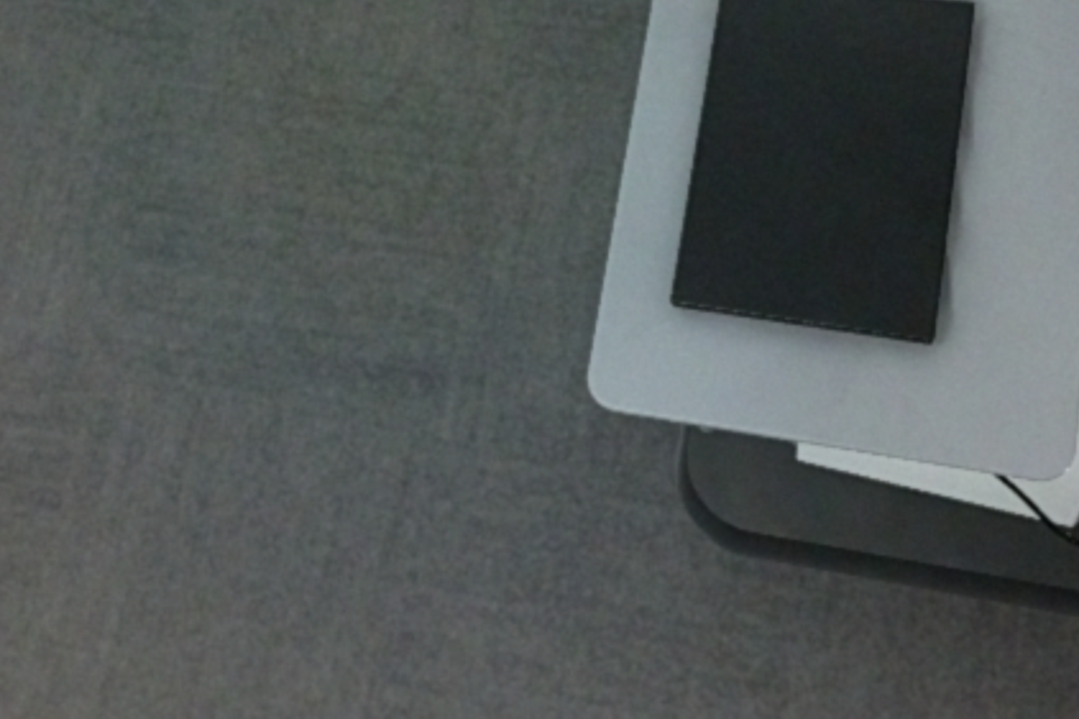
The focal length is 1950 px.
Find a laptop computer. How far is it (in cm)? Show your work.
Position in the image: (850, 234)
Edge pixels: (695, 141), (953, 173)
Size in the image = √((953 − 695)² + (173 − 141)²) = 260 px
True size ≈ 22.9 cm
Depth = focal length × true size / size in the image = 1950 × 22.9 / 260 = 171.8 cm
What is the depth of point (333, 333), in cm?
268.0
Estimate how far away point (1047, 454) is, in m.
1.65
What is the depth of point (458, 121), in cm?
274.4
